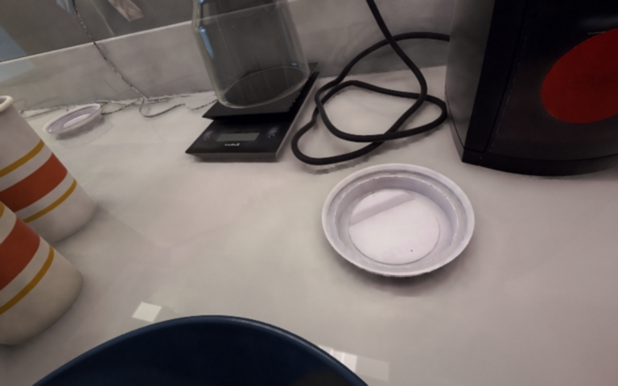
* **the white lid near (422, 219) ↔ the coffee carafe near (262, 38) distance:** 23 centimeters.
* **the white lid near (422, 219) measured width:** 9 centimeters.
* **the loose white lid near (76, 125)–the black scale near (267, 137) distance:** 38 centimeters.
